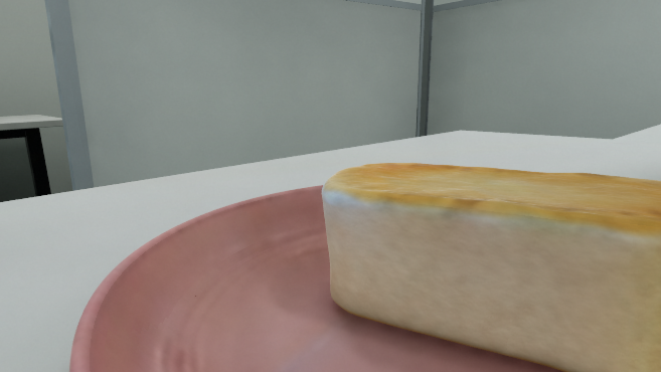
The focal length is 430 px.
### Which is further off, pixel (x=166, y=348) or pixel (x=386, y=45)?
Pixel (x=386, y=45).

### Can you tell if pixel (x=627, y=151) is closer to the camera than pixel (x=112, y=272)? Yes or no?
No.

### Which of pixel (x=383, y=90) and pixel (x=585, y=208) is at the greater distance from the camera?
Pixel (x=383, y=90).

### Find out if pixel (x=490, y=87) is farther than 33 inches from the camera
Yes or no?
Yes.

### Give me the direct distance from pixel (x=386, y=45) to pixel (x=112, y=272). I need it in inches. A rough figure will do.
Around 49 inches.

